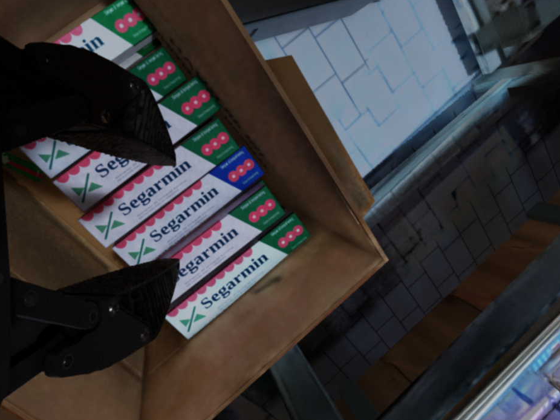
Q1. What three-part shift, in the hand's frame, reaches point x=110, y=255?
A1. Along the gripper's own axes, point x=110, y=255 is offset from the fingertips by 26.7 cm to the left, 7.0 cm down and 33.6 cm forward.

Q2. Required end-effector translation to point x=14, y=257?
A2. For the jaws to reach point x=14, y=257, they need to travel 25.1 cm to the left, 4.9 cm down and 15.2 cm forward.

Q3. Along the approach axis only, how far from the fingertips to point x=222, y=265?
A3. The approach depth from the fingertips to point x=222, y=265 is about 23.2 cm.

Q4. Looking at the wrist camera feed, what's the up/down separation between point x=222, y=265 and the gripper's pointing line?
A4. In tool coordinates, the vertical delta from the gripper's pointing axis to point x=222, y=265 is 6.7 cm down.

